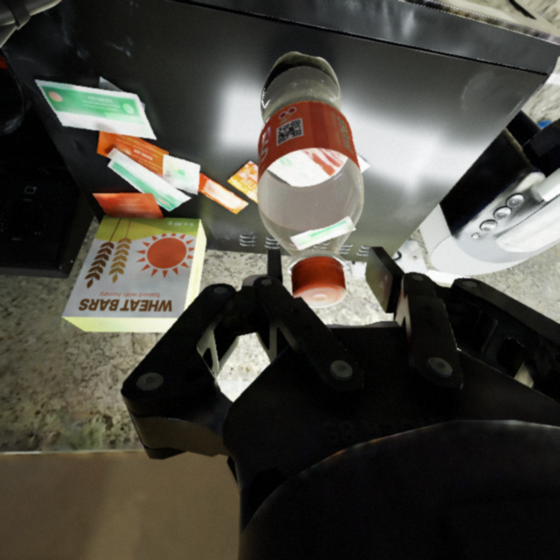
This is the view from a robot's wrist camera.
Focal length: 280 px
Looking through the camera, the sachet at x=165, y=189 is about 356 millimeters away.
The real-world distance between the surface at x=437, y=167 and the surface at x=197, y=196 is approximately 303 millimeters.
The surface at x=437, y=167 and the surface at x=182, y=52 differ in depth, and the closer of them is the surface at x=182, y=52.
